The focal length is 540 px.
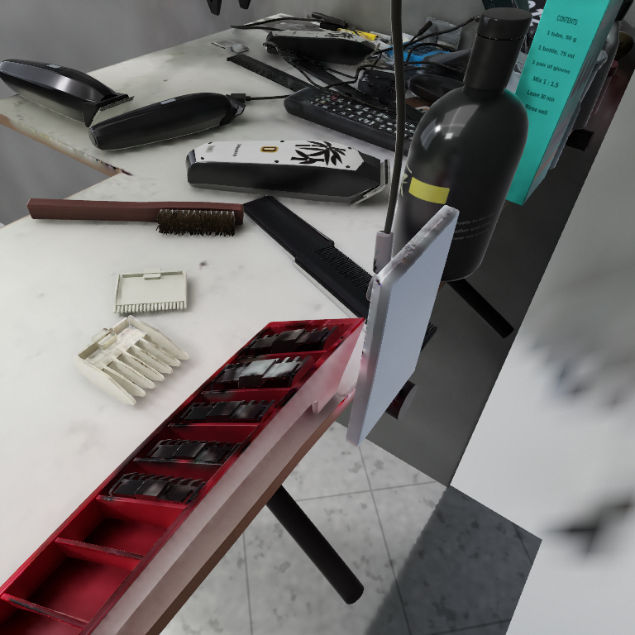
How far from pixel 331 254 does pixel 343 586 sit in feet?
1.242

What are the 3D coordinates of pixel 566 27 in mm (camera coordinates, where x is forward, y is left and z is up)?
(406, -188, 218)

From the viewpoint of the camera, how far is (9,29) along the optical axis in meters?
1.409

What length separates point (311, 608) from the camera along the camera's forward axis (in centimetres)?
116.7

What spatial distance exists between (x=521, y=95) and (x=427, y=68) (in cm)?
25.6

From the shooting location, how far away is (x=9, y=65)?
1.943ft

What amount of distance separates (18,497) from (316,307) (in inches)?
8.27

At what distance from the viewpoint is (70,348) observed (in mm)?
340

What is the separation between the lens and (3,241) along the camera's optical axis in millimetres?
416

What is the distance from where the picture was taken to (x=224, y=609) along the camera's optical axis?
1155mm

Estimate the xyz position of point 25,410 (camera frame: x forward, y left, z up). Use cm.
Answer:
(30.4, 16.5, -5.2)

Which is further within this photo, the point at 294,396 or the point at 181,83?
the point at 181,83

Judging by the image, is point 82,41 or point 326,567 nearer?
point 326,567

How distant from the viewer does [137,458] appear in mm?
231

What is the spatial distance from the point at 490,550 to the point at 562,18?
119.9 centimetres

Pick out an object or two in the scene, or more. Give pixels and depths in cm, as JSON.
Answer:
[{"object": "black clipper", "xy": [50, 85], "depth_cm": 55.1}, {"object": "brown cleaning brush", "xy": [161, 211], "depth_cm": 43.2}, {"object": "black trimmer", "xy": [146, 120], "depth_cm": 52.7}, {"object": "black long comb", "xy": [274, 77], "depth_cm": 69.5}, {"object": "hair clipper", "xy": [357, 179], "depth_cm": 46.2}]

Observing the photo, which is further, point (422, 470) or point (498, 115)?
point (422, 470)

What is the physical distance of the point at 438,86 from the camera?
2.152 feet
